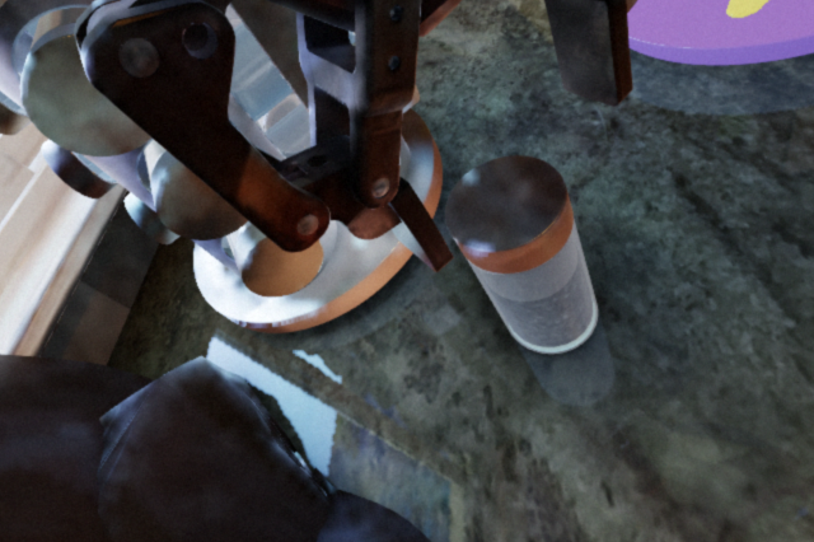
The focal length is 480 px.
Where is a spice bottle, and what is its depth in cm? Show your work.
Pixel: (534, 303)
Opposite edges: (498, 312), (589, 278)
Size in the image = sqrt((589 - 498)**2 + (312 - 278)**2) = 97 px
Physical size ~ 3.9 cm
Distance = focal length * physical size / size in the image = 480 * 3.9 / 97 = 19.3 cm
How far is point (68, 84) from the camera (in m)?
0.156
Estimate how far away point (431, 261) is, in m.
0.140
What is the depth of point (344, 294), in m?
0.272
